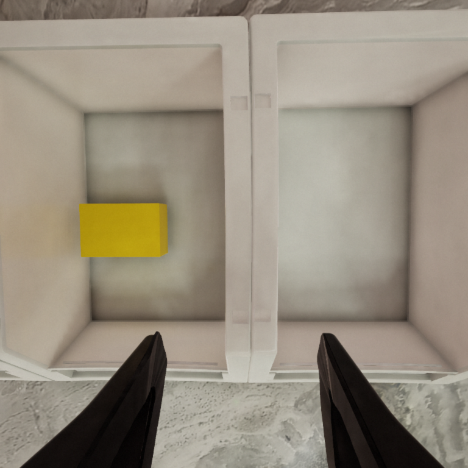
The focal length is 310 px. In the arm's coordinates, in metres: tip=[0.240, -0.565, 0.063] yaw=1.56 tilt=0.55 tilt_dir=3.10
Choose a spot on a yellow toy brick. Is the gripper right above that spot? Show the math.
Yellow toy brick: at (148, 233)
Where the gripper would land: (240, 317)
Error right in the image ≈ -0.055 m
Error up in the image ≈ 0.034 m
Image right, in the arm's axes = (cos(yaw), sin(yaw)) = (cos(1.56), sin(1.56)) = (0.011, 1.000)
Image up, in the arm's axes = (-sin(yaw), cos(yaw)) = (-1.000, 0.011)
Move = error right * image right + error up * image up = -0.055 * (0.011, 1.000) + 0.034 * (-1.000, 0.011) = (-0.035, -0.055) m
Target = tip + move = (0.240, -0.565) + (-0.035, -0.055) = (0.205, -0.620) m
Distance to move = sqrt((-0.035)^2 + (-0.055)^2) = 0.065 m
Lined up (within 0.02 m)? 0.065 >= 0.02, so no
